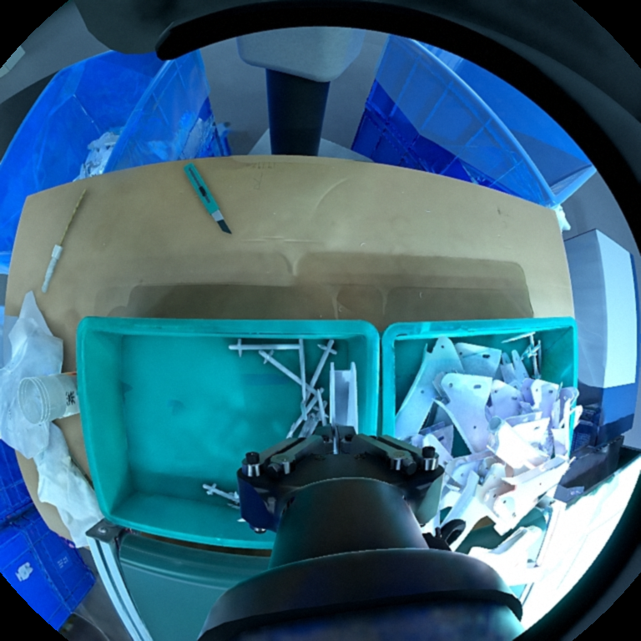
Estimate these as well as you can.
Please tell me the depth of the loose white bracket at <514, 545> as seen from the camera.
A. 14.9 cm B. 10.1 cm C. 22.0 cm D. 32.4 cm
C.
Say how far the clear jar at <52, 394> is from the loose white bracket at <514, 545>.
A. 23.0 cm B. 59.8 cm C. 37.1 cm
B.
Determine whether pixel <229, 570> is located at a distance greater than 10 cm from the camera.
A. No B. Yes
B.
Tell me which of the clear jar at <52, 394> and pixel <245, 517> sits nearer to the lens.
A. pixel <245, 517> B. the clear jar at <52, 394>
A.
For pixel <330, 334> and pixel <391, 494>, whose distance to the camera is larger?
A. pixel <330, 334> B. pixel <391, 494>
A.
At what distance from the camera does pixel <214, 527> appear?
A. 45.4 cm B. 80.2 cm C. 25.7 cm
C.
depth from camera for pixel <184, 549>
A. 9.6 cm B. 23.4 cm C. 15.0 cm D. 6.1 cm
B.
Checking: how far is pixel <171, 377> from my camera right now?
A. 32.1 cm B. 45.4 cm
A.
